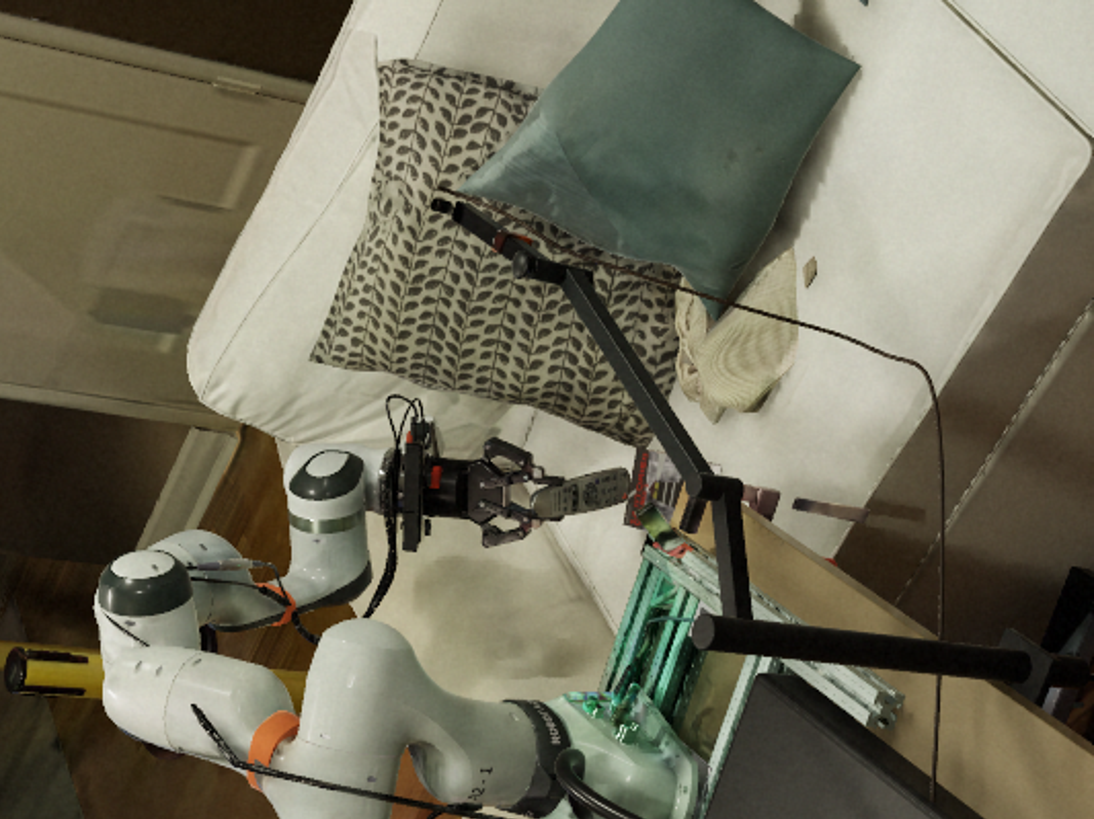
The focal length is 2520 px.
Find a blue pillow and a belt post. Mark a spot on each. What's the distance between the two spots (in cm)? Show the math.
Blue pillow: at (651, 142), depth ≈ 299.3 cm
Belt post: at (62, 678), depth ≈ 356.5 cm
Offset across the image ≈ 104.8 cm
Depth offset = 356.5 − 299.3 = 57.2 cm
Total distance = √(offset across the image² + depth offset²) = √(104.8² + 57.2²) = 119.4 cm
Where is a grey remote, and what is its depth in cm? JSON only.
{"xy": [596, 485], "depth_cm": 314.3}
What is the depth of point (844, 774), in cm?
243.8
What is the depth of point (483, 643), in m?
3.316
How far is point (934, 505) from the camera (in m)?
2.992
